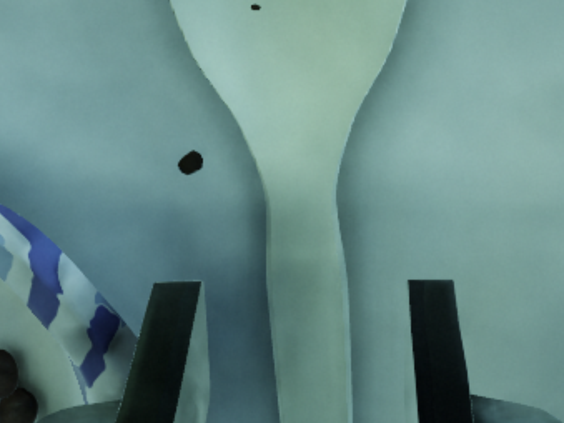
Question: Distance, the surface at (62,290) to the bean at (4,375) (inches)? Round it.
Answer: approximately 2 in

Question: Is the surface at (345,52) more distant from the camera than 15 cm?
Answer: yep

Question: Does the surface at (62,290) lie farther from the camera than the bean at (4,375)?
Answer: nope

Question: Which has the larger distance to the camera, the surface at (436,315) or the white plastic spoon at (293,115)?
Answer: the white plastic spoon at (293,115)

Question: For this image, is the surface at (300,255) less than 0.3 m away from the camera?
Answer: yep

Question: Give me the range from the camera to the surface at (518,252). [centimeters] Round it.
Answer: approximately 22 cm

